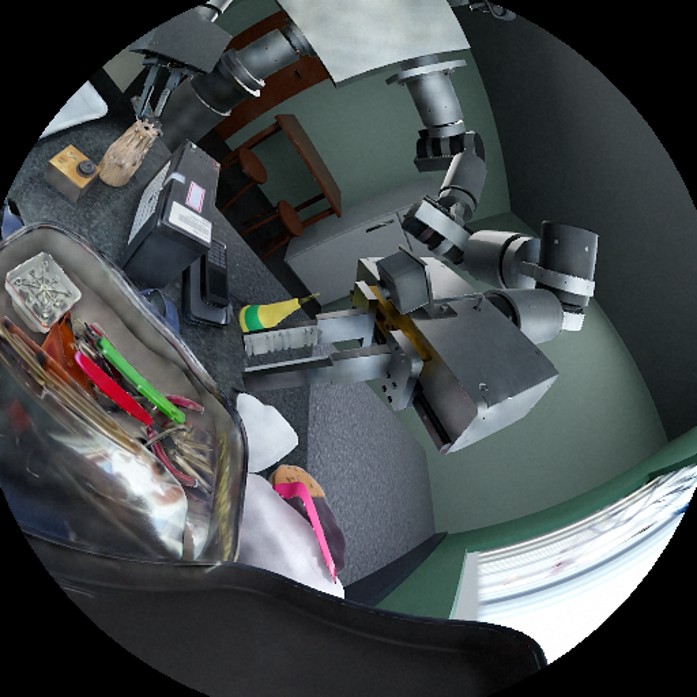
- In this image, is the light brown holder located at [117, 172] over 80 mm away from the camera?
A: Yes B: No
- A: Yes
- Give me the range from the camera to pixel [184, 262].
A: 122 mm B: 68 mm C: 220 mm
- C: 220 mm
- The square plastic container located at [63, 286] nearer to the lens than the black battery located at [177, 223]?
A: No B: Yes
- B: Yes
